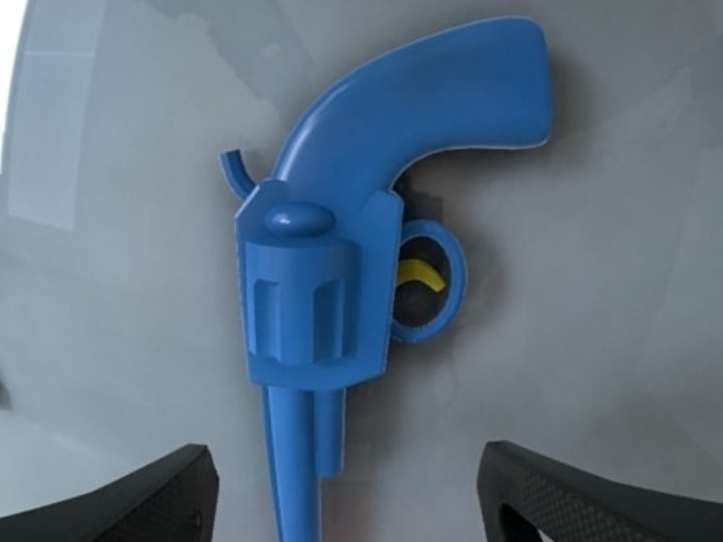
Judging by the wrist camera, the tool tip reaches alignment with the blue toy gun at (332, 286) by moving up.
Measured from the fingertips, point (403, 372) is 5.4cm away.
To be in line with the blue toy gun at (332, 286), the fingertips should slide 0.4cm to the left.
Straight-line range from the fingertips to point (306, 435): 3.6cm.
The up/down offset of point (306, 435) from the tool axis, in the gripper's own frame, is 1.2cm down.
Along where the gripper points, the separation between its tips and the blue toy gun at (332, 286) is 2.5cm.
